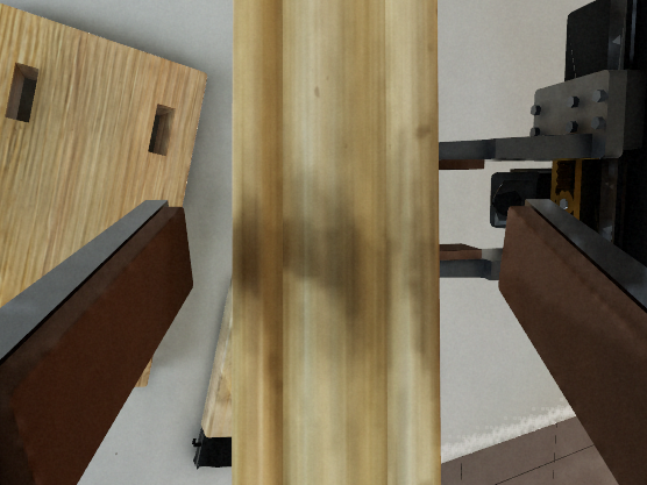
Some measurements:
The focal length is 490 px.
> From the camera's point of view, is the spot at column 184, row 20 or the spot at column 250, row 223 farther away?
the spot at column 184, row 20
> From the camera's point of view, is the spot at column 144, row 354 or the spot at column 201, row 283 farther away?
the spot at column 201, row 283
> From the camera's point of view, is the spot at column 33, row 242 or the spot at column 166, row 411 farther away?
the spot at column 166, row 411
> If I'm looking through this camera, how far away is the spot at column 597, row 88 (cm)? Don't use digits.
fifteen centimetres
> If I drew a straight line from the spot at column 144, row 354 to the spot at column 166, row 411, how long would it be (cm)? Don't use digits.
thirty-six centimetres
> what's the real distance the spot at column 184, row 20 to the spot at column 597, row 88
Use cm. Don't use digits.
thirty-one centimetres
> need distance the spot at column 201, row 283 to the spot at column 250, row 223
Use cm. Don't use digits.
thirty-three centimetres
